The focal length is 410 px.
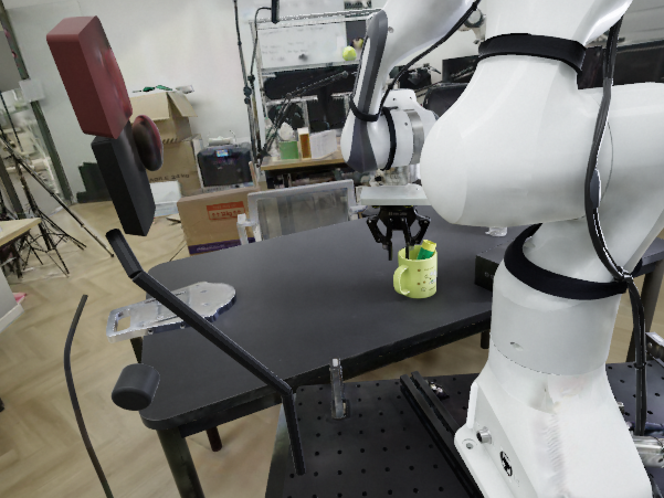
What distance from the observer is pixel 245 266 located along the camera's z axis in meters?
1.179

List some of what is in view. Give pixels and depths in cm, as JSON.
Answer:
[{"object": "yellow-green cup", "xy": [417, 284], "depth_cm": 91.2}]

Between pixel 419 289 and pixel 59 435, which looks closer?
pixel 419 289

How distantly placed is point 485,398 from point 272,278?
0.729 metres

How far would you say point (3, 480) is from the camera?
148.6cm

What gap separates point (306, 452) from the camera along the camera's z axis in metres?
0.551

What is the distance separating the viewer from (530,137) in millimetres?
299

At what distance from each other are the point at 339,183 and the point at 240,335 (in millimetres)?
1003

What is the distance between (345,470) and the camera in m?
0.520

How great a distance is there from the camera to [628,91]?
32.1 centimetres

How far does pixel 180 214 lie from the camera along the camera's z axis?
2294 millimetres

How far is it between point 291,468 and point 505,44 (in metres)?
0.524

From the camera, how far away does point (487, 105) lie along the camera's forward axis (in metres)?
0.312

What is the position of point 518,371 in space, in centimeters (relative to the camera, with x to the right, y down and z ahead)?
(18.4, 12.1, 40.5)

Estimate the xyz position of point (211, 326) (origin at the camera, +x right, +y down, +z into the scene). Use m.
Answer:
(-0.121, 0.078, 0.418)

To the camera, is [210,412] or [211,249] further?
[211,249]

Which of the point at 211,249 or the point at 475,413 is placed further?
the point at 211,249

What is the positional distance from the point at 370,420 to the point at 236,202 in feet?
6.112
